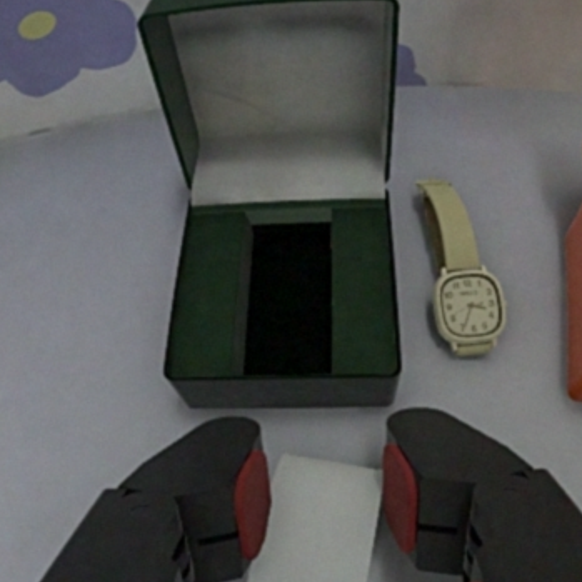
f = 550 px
(1) Compute the depth of the pale yellow-green wristwatch located at column 462, row 316 in camera coordinates. (in cm)
Solution: 24.8
(2) Using depth, how far is point column 227, row 202 from the pale yellow-green wristwatch located at column 462, row 316 in cm?
Solution: 12.6
(3) How far into the scene is point column 127, row 264, counting from the camera in cm?
Solution: 30.5
